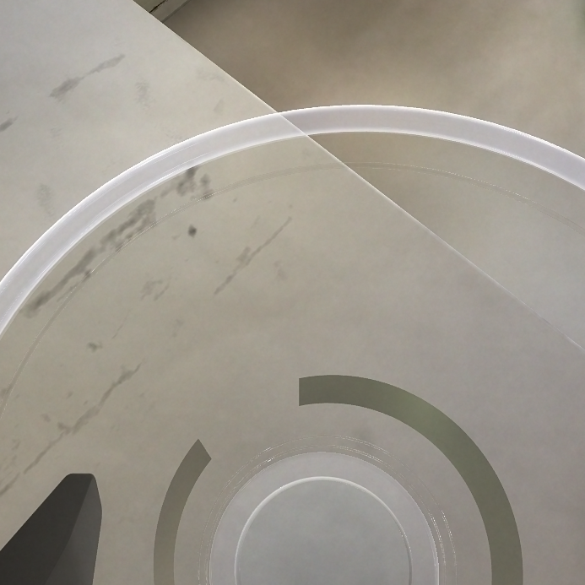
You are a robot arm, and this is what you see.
1. depth from camera for the spot at [248, 54]
In metres, please. Use a full sentence.
The estimated depth of the spot at [248, 54] from the camera is 0.534 meters.
2. Looking at this photo, what's the depth of the spot at [260, 55]? In metres, please. Use a full sentence.
Measured from the camera, the spot at [260, 55] is 0.533 meters away.
3. the spot at [21, 103] or the spot at [497, 53] nearer to camera
Use a full sentence.
Between the spot at [21, 103] and the spot at [497, 53], the lens is nearest to the spot at [21, 103].
4. The spot at [551, 22] is how far from the camera? In metres, please. Use a full sentence.
The camera sees the spot at [551, 22] at a depth of 0.537 meters.
5. If I drew a straight line from the spot at [248, 54] to the spot at [551, 22], how long would it be? In metres, please. Use a full sentence.
The actual distance between the spot at [248, 54] and the spot at [551, 22] is close to 0.221 meters.
